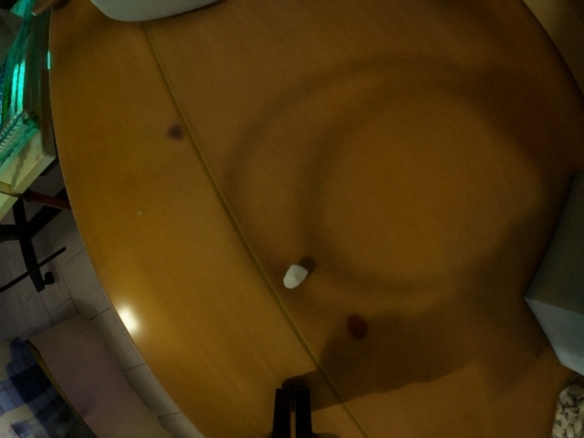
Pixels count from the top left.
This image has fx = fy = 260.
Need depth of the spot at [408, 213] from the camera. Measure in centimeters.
It's 11.3 cm away.

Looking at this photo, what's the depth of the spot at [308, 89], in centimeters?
11.3 cm, roughly.

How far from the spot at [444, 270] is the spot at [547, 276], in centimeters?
It's about 7.9 cm.

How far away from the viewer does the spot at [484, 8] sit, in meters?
Depth: 0.115 m.

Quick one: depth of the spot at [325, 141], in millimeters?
Roughly 113 mm.

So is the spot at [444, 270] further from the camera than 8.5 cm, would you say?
Yes.

